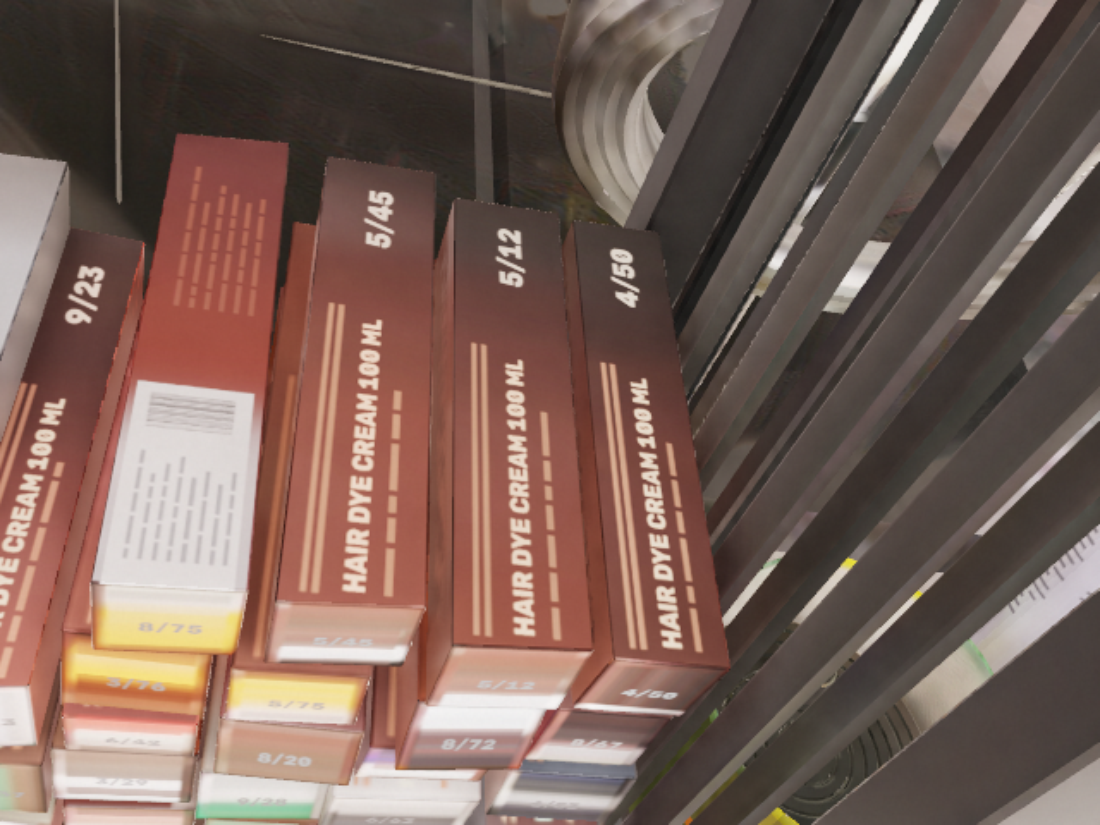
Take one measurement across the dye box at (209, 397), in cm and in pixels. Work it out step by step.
Actual size ≈ 3.9 cm
Edges: (127, 390), (266, 403)
Size in pixels = √((266 - 127)² + (403 - 390)²) = 140 px
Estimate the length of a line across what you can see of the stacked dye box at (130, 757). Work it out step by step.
Actual size ≈ 4.5 cm
Edges: (51, 751), (197, 763)
Size in pixels = √((197 - 51)² + (763 - 751)²) = 146 px
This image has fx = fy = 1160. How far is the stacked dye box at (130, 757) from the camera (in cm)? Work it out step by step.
Distance from the camera = focal length · actual size / size in pixels = 1160 · 4.5 / 146 = 35.8 cm
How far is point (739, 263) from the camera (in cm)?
39.3
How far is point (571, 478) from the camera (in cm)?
35.7
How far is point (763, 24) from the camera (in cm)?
39.3
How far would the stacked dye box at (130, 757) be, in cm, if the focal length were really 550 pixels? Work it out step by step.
Distance from the camera = focal length · actual size / size in pixels = 550 · 4.5 / 146 = 17.0 cm
